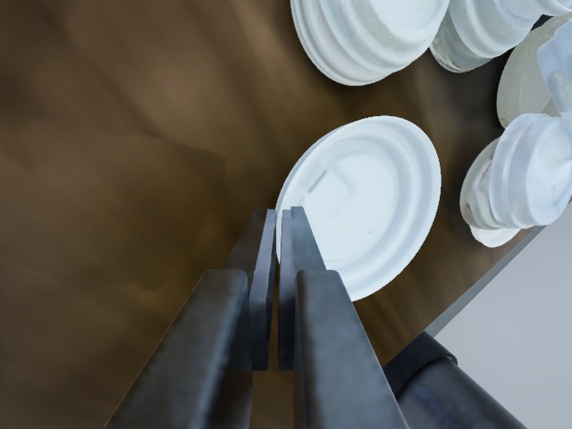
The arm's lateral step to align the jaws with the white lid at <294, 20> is 0.7 centimetres right.
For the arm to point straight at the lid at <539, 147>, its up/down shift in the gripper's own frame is 2.1 centimetres up.
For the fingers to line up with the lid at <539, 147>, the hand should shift 17.0 centimetres right.
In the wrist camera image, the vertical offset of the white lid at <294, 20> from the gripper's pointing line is 8.5 centimetres up.
